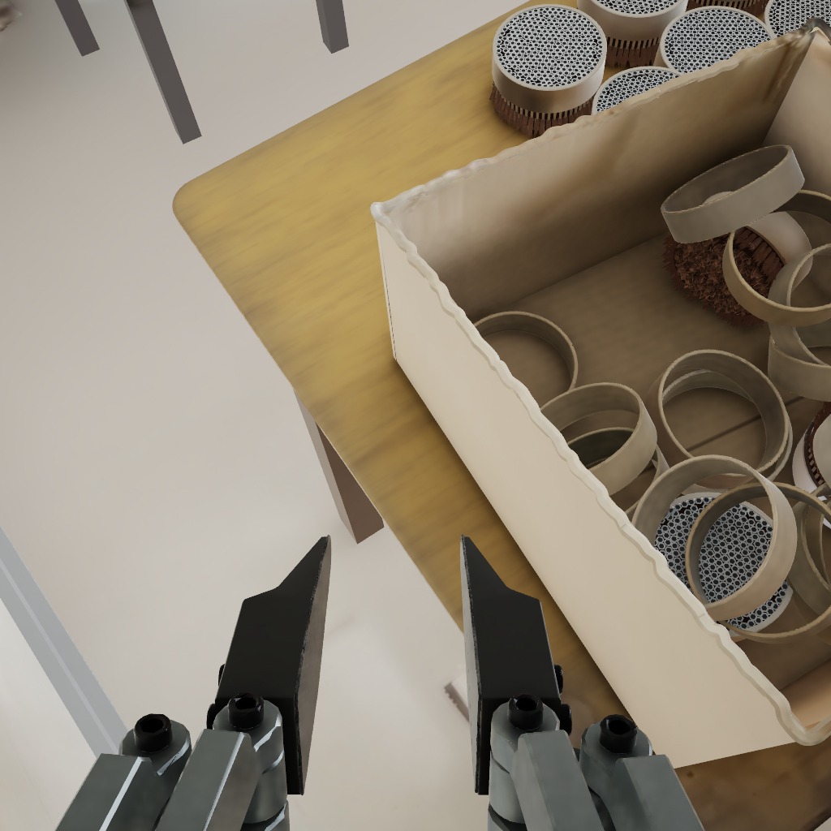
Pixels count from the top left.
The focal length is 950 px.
The vertical component of the ring seen at 772,582's offset from the gripper axis, in the wrist image, is 17.9 centimetres down.
The vertical component of the point at 579,673's offset from the gripper axis, in the wrist image, is 29.0 centimetres down.
The vertical component of the point at 732,563's offset from the gripper axis, in the wrist image, is 20.7 centimetres down.
Distance from the fingertips to the point at 532,417: 29.9 centimetres.
The forward offset of the ring seen at 772,582 from the gripper's fingertips along the tool axis is 25.1 centimetres.
Only counting the approach direction, the point at 732,563 is forward of the fingertip plane by 31.2 centimetres.
The lateral shift required before the jaws line up with the ring seen at 772,582 is 19.4 centimetres to the right.
